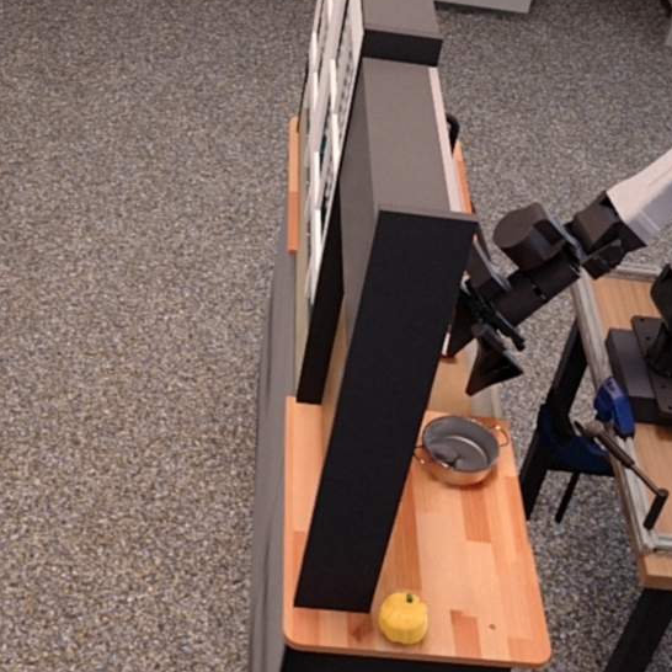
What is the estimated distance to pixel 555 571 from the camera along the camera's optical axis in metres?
2.22

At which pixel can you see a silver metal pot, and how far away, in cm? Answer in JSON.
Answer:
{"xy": [465, 459], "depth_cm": 161.9}

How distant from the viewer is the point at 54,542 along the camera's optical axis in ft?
6.88

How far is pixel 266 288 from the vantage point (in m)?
2.69

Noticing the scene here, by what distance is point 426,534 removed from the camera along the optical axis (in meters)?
1.52

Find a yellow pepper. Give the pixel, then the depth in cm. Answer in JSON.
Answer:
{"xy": [409, 617], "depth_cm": 136.6}

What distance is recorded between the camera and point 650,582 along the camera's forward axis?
1.53 meters

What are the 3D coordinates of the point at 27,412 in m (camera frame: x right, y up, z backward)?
(-0.548, -0.137, -2.309)

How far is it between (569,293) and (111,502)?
1.18 meters

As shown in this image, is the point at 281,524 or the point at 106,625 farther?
the point at 106,625

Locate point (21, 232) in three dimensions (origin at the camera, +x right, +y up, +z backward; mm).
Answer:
(-656, 217, -2710)

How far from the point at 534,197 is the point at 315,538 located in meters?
1.95

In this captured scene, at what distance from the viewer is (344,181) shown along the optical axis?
4.556ft

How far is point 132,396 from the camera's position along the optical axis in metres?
2.38

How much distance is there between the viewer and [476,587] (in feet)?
4.81

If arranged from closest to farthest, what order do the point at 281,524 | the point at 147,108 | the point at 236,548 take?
the point at 281,524
the point at 236,548
the point at 147,108

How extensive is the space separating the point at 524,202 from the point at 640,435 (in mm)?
1472

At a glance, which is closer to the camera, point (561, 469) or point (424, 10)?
point (424, 10)

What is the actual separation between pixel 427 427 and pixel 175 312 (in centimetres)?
108.3
